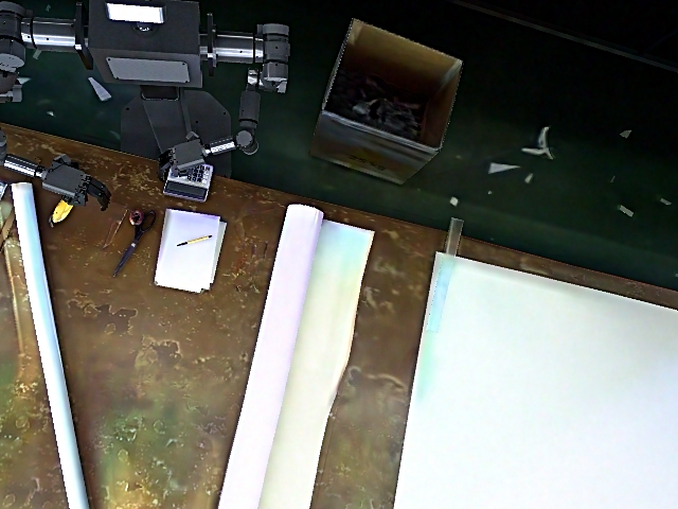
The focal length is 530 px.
Check if the brown cardboard box at 404,58 is closer to camera than the long white roll at 27,224.
Options: Yes | No
Answer:
No
Distance of the scissors at 141,221 from the lens?
Options: 3.95 m | 2.05 m
Answer:
2.05 m
Which one's further back, the point at 315,159 or the short pale ruler at 453,222?
Options: the point at 315,159 | the short pale ruler at 453,222
Answer:
the point at 315,159
What distance is there between the point at 233,325 and the point at 405,478?
Options: 0.91 m | 1.95 m | 1.34 m
Answer:
0.91 m
depth from camera for the paper sheet at 176,270
Options: 2.06 m | 3.70 m
Answer:
2.06 m
depth from camera for the point at 212,456
Options: 2.00 m | 0.95 m
Answer:
2.00 m
is the point at 405,478 closer than 4 m to the camera
Options: Yes | No
Answer:
Yes
How far is the point at 233,325 from me, looking through this camera?
Options: 4.57 m | 2.08 m
Answer:
2.08 m
